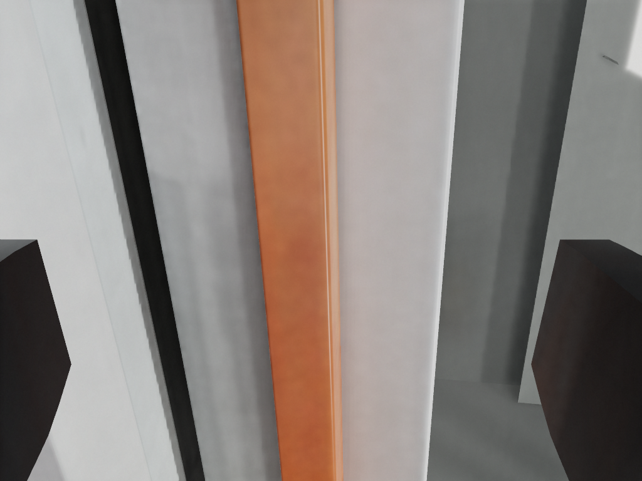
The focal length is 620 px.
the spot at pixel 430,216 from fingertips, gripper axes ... 4 cm to the right, 5 cm down and 12 cm forward
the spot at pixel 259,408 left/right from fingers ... 2 cm to the left
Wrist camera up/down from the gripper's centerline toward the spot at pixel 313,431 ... Down
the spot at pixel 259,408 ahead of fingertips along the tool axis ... 12 cm
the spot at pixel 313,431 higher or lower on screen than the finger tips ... Lower
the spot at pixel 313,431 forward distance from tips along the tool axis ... 10 cm
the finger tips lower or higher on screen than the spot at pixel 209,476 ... Higher
